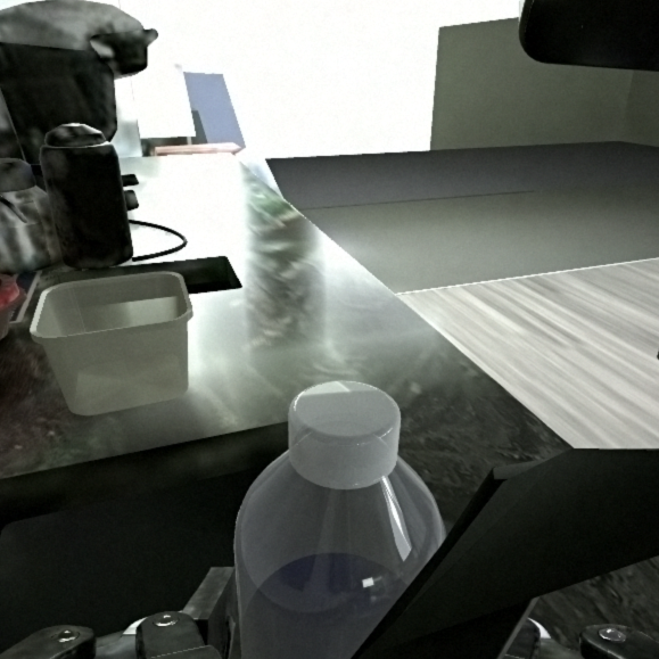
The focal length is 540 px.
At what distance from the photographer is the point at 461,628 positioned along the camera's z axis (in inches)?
1.21

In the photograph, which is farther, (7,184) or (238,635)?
(7,184)

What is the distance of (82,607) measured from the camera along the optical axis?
0.579m

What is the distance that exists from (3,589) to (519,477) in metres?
0.653

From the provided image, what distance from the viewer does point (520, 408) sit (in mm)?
453

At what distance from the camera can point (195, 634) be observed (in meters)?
0.108

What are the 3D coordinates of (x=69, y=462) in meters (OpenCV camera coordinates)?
(-0.189, 0.097, 0.394)

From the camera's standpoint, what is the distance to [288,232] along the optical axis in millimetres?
931

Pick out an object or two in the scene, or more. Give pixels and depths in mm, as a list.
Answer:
- black cylinder (93,165): 707 mm
- plastic tub (131,334): 412 mm

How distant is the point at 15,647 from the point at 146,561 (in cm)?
53.4

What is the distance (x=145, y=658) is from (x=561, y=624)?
9.98 inches

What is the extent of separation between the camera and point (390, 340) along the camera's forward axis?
0.564 meters

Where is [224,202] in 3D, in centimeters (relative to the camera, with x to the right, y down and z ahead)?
(-22.2, -27.1, 114.2)

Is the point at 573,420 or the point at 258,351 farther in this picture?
the point at 573,420

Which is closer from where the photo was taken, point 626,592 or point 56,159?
point 626,592

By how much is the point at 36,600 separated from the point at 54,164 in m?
0.514

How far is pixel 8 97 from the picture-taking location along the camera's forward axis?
885mm

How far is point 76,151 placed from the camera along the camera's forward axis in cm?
69.3
